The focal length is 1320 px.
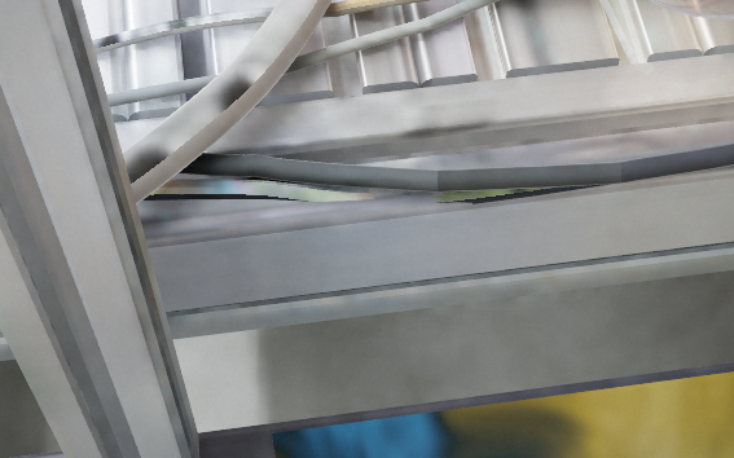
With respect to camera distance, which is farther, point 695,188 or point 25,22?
point 695,188

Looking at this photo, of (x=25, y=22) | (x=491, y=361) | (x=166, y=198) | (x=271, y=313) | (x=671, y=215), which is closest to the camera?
(x=25, y=22)

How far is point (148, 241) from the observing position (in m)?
0.34

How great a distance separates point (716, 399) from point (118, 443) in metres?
0.19

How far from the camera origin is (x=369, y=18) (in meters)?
0.37

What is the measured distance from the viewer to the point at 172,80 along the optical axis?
0.36 m

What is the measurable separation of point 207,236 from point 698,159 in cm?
12.8

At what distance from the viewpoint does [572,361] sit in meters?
1.15

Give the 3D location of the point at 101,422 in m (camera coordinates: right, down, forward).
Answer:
(-0.070, 0.051, 0.350)

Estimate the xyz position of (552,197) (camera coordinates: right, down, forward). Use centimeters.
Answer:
(4.9, -0.8, 34.7)

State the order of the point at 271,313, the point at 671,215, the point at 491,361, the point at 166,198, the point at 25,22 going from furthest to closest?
1. the point at 491,361
2. the point at 271,313
3. the point at 671,215
4. the point at 166,198
5. the point at 25,22

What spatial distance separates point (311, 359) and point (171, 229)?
817 millimetres

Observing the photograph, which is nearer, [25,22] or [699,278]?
[25,22]

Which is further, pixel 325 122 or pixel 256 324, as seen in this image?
pixel 256 324

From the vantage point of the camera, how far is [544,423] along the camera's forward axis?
1.368ft

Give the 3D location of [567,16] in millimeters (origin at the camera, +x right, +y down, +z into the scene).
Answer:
(57, -60, 374)

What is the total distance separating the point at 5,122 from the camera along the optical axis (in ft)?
0.79

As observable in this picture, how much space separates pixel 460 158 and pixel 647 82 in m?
0.06

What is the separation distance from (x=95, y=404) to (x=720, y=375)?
0.665ft

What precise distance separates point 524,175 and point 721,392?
0.13 m

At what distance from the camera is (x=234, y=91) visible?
339 mm

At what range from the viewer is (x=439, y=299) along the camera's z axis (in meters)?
0.41

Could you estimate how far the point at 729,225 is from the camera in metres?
0.37
